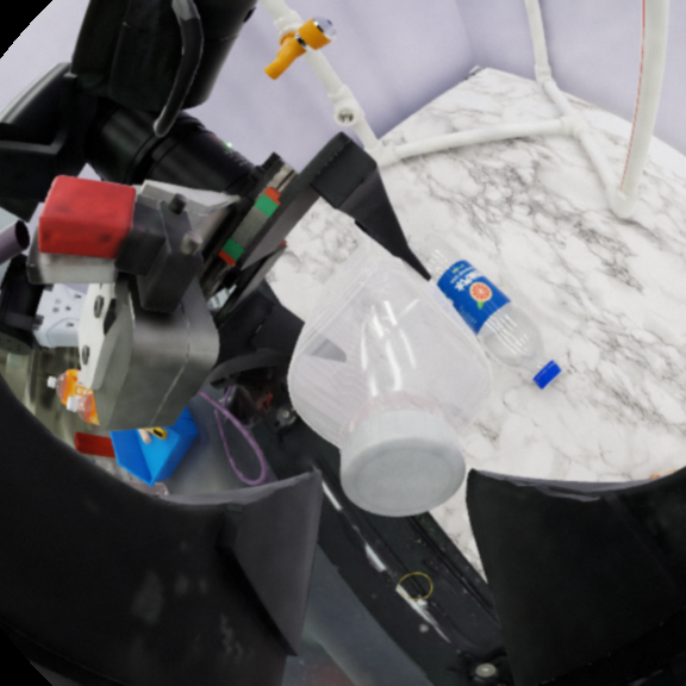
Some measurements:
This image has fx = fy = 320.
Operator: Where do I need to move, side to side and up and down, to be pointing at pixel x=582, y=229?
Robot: right by 10.9 in, then up by 2.6 in
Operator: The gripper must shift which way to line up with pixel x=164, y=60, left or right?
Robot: left
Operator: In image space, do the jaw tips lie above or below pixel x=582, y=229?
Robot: below
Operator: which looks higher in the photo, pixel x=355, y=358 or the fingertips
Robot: pixel x=355, y=358
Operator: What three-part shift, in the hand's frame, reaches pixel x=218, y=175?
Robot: left by 2.9 in, then up by 3.8 in, then forward by 2.5 in
